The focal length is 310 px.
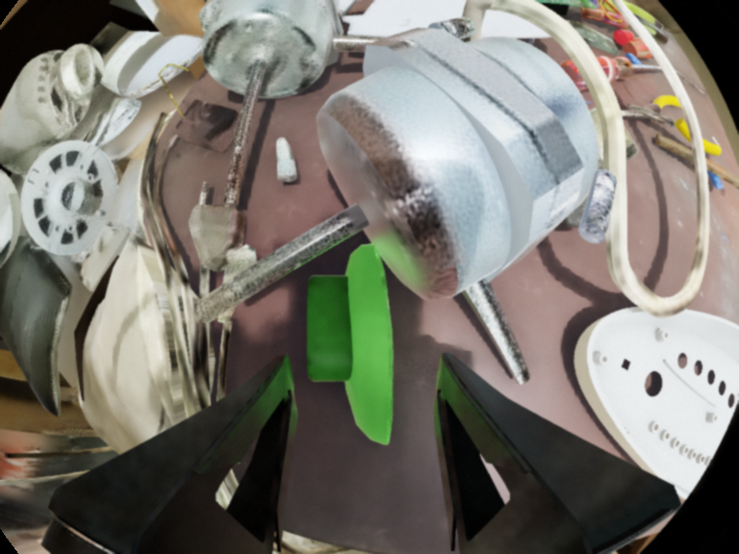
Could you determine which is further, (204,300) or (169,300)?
(169,300)

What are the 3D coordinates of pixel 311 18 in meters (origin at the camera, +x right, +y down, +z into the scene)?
(-0.032, -0.140, 0.124)

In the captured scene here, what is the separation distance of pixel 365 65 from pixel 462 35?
0.115ft

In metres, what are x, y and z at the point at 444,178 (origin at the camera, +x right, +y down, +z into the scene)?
(0.016, -0.021, 0.063)

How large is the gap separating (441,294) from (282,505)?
79mm

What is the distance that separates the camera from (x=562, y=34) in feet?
0.197

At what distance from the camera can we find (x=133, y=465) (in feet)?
0.113

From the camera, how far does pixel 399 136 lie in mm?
62

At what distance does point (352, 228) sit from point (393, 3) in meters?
0.195

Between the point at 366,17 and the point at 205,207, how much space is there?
0.165 m

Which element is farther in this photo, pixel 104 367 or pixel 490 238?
pixel 104 367

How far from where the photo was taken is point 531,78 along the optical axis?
0.210 ft

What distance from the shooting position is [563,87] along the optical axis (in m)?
0.065

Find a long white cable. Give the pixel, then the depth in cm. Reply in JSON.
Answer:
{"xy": [612, 238], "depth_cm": 7.9}

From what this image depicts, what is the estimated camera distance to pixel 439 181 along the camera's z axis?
6.3 cm

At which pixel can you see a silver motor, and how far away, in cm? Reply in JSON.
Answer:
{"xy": [254, 60], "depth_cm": 13.8}

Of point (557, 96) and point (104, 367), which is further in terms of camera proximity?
point (104, 367)

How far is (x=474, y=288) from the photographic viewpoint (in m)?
0.107

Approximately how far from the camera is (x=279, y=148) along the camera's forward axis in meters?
0.149
